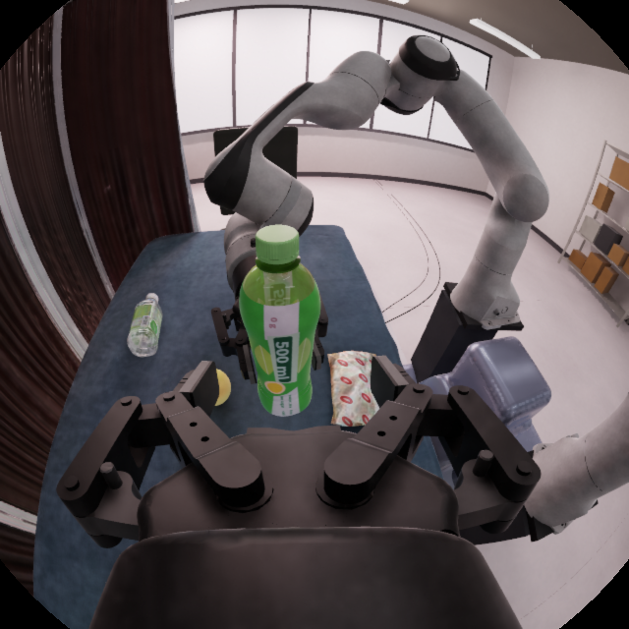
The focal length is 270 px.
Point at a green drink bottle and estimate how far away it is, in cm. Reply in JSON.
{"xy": [284, 369], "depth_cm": 23.6}
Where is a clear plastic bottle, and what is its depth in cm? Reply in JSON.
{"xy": [143, 325], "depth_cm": 47.5}
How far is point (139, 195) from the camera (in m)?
0.793
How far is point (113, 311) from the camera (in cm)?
58.4
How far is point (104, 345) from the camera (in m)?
0.502
